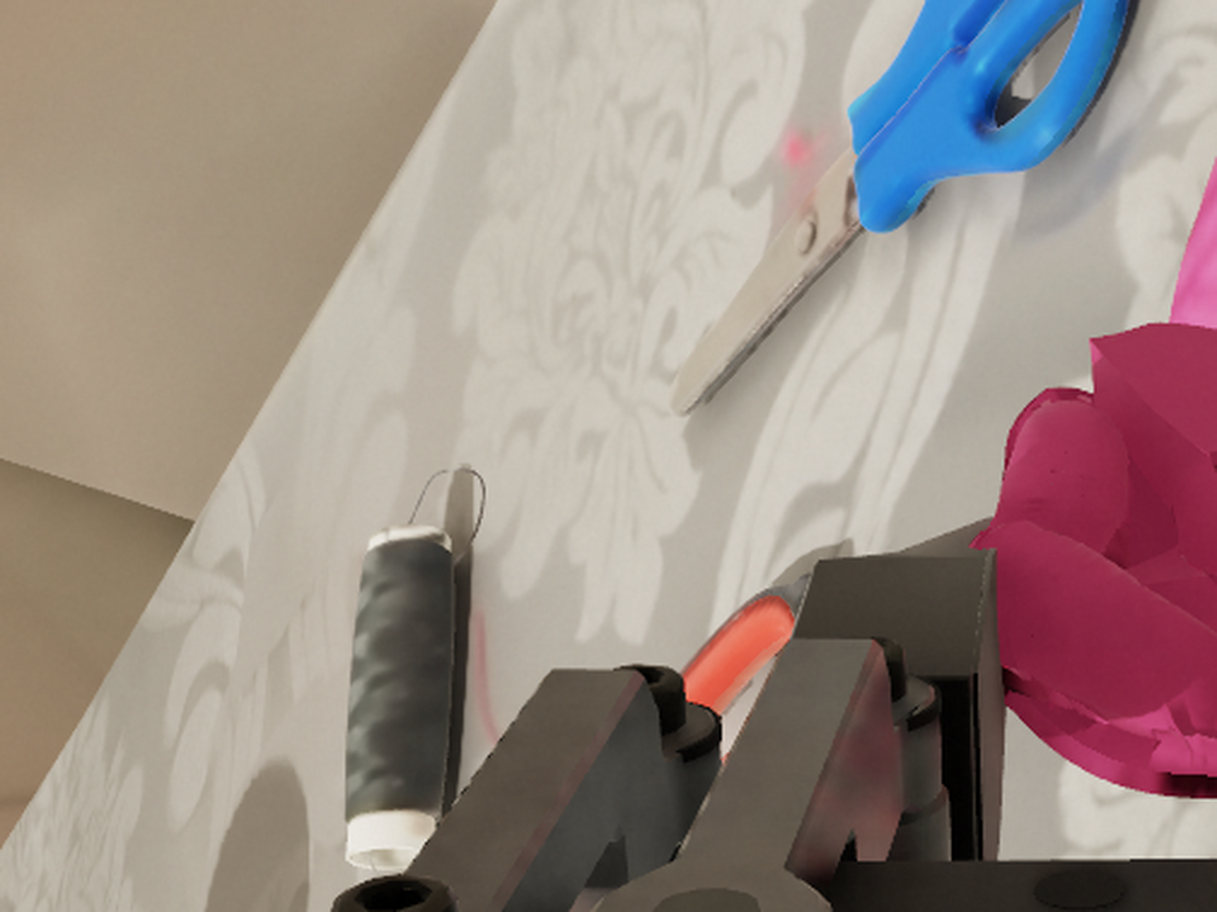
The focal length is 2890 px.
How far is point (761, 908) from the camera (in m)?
0.127
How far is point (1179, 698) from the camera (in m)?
0.209
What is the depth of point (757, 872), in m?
0.131
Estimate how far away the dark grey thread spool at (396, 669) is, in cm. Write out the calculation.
Physical size ≈ 1.9 cm
Edge pixels: (350, 663), (450, 677)
Size in pixels = √((450 - 350)² + (677 - 663)²) = 101 px
Depth = focal length × physical size / size in pixels = 2890 × 1.9 / 101 = 54.4 cm
